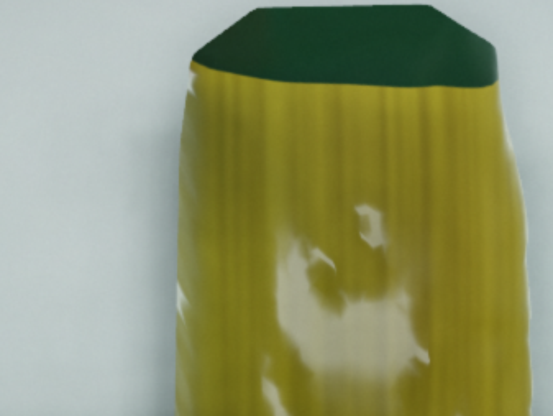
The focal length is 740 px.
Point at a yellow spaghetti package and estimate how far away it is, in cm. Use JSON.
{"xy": [343, 332], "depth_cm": 15.3}
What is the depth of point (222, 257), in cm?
15.9
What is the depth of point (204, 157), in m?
0.17
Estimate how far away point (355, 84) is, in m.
0.16
